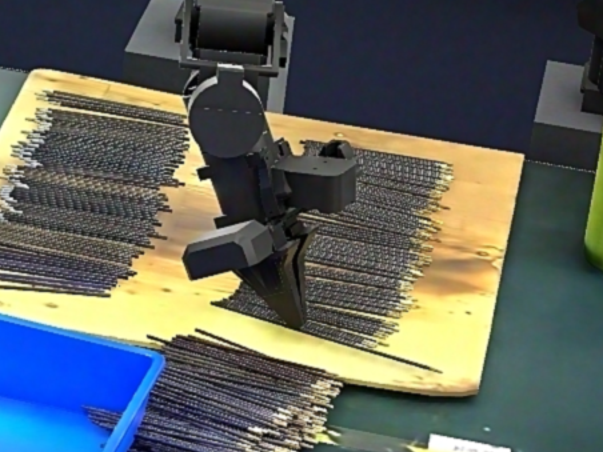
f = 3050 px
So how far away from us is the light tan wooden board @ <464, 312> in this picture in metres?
2.48 m.
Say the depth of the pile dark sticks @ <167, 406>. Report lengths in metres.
2.29 m.
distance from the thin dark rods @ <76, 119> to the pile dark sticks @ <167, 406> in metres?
0.48 m.
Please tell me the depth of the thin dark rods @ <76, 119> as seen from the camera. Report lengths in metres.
2.70 m.
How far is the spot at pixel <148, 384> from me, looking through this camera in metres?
2.23 m.
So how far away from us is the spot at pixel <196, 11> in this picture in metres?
2.35 m.
